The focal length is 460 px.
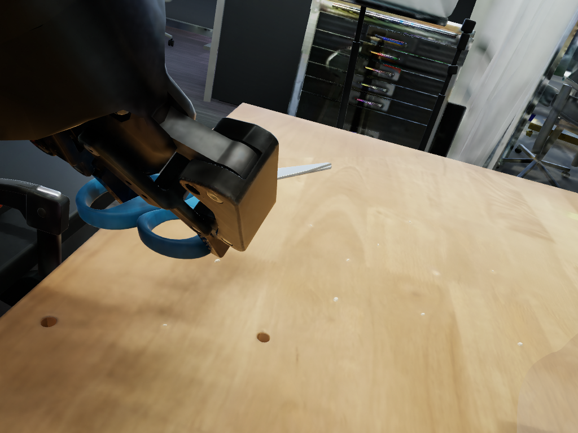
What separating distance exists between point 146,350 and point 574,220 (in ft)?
1.98

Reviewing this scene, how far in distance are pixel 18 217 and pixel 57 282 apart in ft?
0.30

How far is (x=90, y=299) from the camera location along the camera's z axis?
304mm

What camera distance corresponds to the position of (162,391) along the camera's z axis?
256 millimetres

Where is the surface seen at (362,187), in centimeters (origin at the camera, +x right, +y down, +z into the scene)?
(9.1, -3.6, 57.2)

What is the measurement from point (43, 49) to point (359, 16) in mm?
1446

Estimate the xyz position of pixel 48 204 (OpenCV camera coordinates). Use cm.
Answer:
(-16.6, -0.8, 32.0)

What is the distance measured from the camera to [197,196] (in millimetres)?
153

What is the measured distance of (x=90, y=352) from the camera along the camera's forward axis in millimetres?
268

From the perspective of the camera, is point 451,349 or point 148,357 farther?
point 451,349

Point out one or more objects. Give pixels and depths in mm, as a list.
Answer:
- blue scissors (122, 214): 237 mm

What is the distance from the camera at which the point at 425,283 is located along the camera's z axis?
412 mm

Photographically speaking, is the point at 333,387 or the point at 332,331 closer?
the point at 333,387

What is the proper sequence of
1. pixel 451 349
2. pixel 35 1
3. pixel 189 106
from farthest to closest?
pixel 451 349, pixel 189 106, pixel 35 1

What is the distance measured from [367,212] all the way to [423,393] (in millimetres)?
245

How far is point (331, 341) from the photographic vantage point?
0.32 metres

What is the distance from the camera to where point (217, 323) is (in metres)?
0.31

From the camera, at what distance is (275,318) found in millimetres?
328
